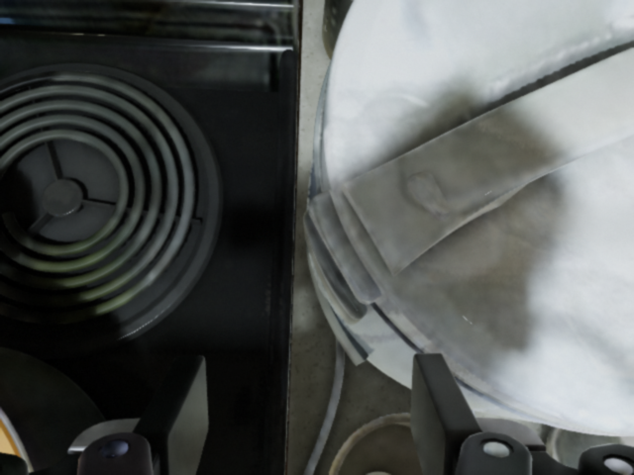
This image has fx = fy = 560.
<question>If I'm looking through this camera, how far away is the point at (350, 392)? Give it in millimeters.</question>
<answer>roughly 442 mm</answer>
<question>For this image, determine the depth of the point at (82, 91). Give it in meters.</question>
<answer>roughly 0.430 m</answer>
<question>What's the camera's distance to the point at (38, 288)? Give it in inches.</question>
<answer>roughly 16.2 in</answer>
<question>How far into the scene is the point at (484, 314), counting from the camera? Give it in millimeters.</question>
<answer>roughly 220 mm</answer>
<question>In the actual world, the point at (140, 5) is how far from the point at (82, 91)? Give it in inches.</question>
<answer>roughly 3.3 in</answer>
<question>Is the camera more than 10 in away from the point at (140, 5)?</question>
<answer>yes</answer>
